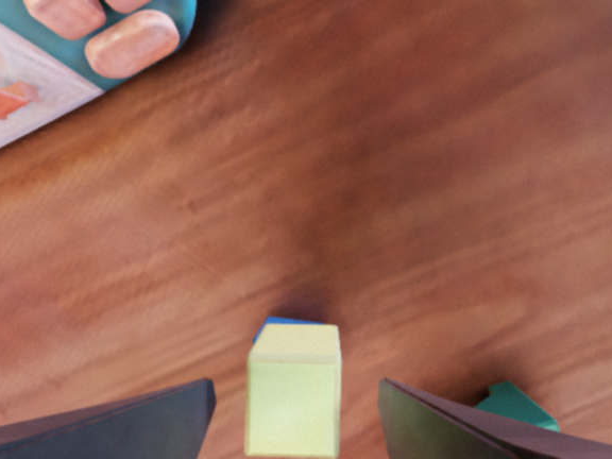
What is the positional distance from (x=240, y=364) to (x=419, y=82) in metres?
0.17

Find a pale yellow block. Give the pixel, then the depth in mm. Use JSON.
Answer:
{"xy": [281, 372], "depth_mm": 86}

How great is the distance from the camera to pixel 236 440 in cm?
14.8

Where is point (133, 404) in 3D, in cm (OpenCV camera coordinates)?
(-3.4, 3.4, 5.8)

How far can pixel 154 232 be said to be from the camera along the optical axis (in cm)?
15.0

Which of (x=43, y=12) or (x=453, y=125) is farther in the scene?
(x=453, y=125)

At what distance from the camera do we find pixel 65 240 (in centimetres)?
15.3

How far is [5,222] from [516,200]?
10.13 inches

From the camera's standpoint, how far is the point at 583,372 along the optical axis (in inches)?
5.37

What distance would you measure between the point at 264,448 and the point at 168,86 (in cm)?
16.0

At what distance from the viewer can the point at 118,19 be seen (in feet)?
0.36

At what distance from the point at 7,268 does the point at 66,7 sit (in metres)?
0.13

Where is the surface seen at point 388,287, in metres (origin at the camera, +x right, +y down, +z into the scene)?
(0.042, 0.029, 0.142)

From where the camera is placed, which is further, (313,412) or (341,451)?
(341,451)

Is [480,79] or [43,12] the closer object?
[43,12]

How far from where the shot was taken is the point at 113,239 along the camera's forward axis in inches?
5.95

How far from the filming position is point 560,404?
13.7 centimetres

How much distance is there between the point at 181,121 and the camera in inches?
5.82
